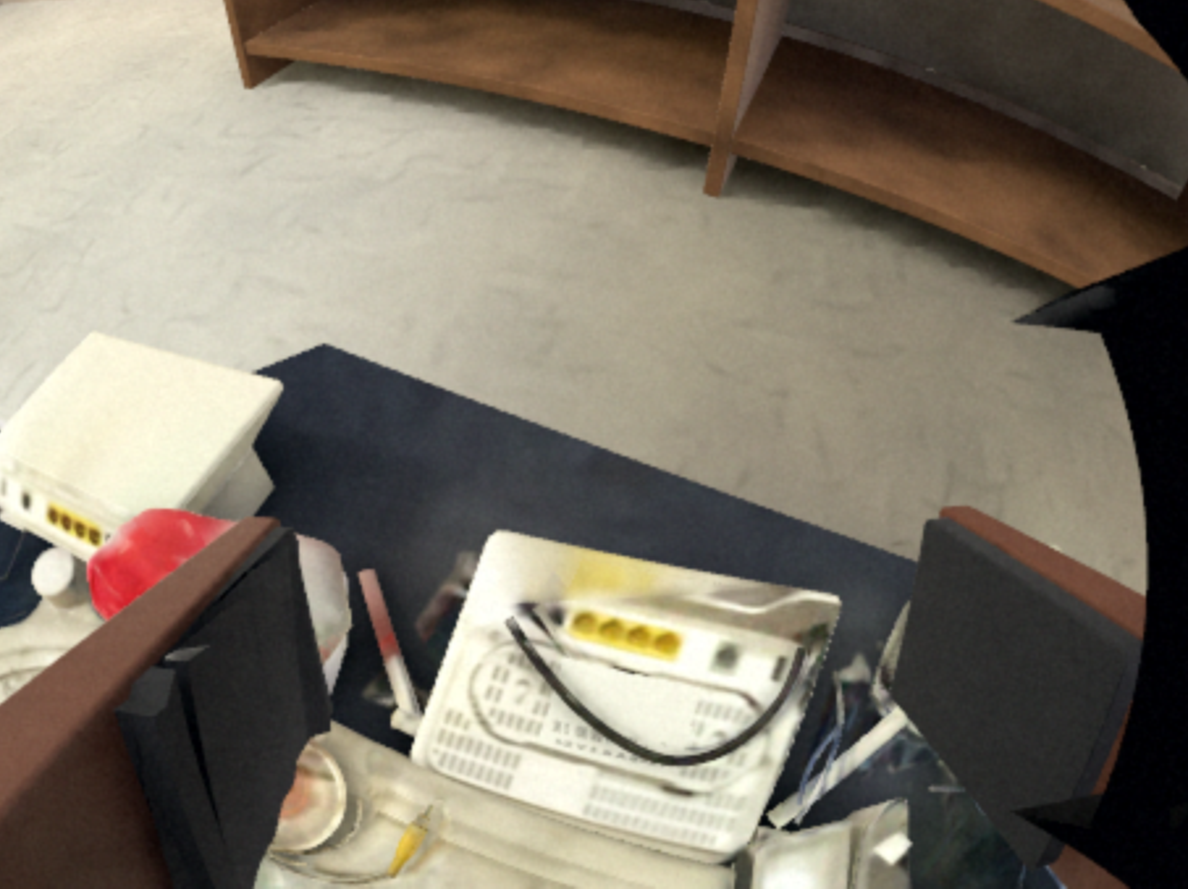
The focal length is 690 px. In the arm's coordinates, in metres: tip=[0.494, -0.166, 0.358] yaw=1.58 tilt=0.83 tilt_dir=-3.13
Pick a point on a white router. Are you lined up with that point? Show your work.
White router: at (586, 607)
Going straight down, the gripper lands at: (545, 812)
Offset right in the image ≈ 0.023 m
Offset up in the image ≈ 0.113 m
Image right, in the arm's axes = (cos(yaw), sin(yaw)) = (cos(1.58), sin(1.58)) = (-0.009, 1.000)
Image up, in the arm's axes = (-sin(yaw), cos(yaw)) = (-1.000, -0.009)
Move = offset right × image right + offset up × image up = 0.023 × (-0.009, 1.000) + 0.113 × (-1.000, -0.009) = (-0.113, 0.022) m
Goal = tip + move = (0.494, -0.166) + (-0.113, 0.022) = (0.381, -0.144) m
Distance to move = √((-0.113)² + 0.022²) = 0.115 m
Lined up (within 0.02 m)? 0.115 ≥ 0.02, so no
